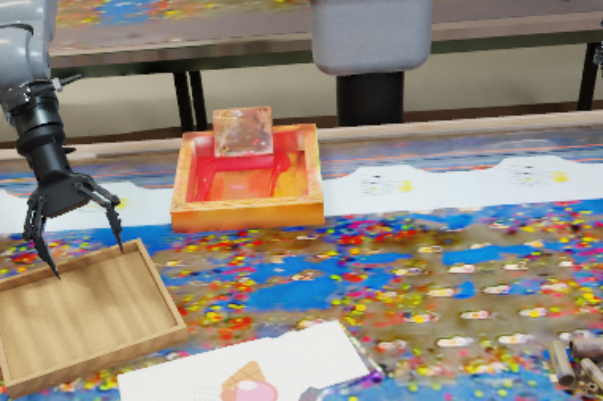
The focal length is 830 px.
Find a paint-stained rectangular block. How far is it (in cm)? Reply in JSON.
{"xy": [232, 140], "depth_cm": 145.3}
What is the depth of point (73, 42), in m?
2.012
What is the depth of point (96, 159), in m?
1.534
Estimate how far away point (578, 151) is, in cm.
141.0
